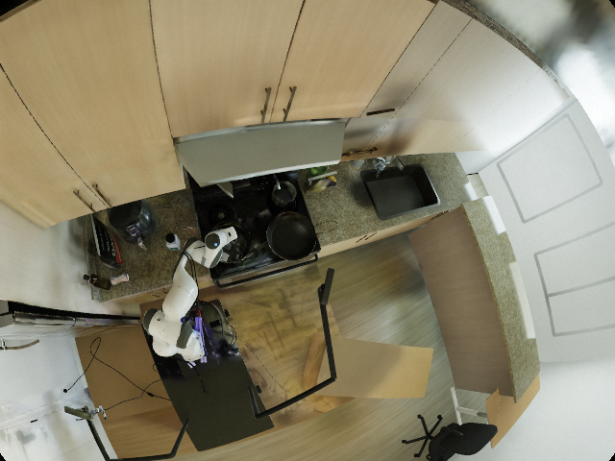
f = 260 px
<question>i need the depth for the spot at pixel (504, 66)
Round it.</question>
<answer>81 centimetres</answer>
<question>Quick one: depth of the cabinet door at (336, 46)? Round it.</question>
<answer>62 centimetres</answer>
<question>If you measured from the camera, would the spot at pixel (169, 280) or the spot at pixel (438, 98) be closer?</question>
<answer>the spot at pixel (438, 98)</answer>
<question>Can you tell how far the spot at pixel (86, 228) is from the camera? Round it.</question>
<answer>131 centimetres</answer>
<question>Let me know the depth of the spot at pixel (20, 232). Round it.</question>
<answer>63 centimetres</answer>
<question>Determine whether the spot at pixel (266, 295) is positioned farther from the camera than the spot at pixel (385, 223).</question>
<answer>yes</answer>
